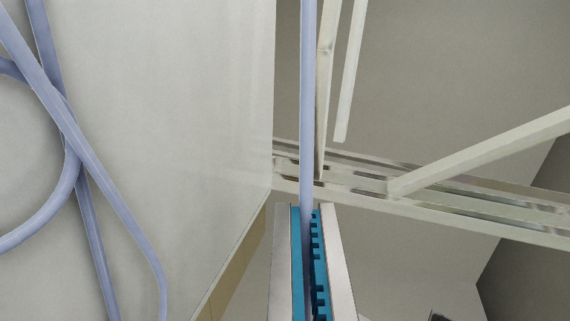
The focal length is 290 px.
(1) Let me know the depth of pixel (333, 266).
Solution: 86 mm
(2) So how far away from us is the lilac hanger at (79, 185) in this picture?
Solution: 118 mm
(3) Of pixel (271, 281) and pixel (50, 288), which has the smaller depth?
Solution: pixel (271, 281)
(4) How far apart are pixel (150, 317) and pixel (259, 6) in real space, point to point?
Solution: 267 mm
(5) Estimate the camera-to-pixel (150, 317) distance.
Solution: 190 mm
